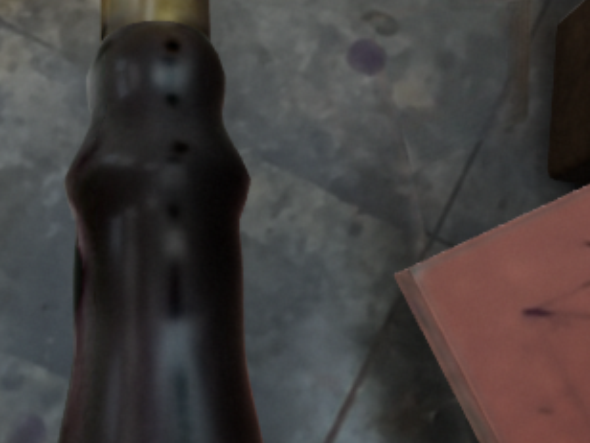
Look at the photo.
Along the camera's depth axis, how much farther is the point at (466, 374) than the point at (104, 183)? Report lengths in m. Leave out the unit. 0.085
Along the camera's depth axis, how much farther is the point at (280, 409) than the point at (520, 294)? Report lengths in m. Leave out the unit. 0.125
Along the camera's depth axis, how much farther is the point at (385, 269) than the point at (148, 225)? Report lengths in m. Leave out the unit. 0.240
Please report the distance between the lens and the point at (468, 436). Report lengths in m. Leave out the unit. 0.330
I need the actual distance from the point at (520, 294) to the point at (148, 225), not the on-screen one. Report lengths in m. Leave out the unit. 0.118
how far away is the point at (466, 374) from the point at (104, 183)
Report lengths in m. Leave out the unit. 0.114
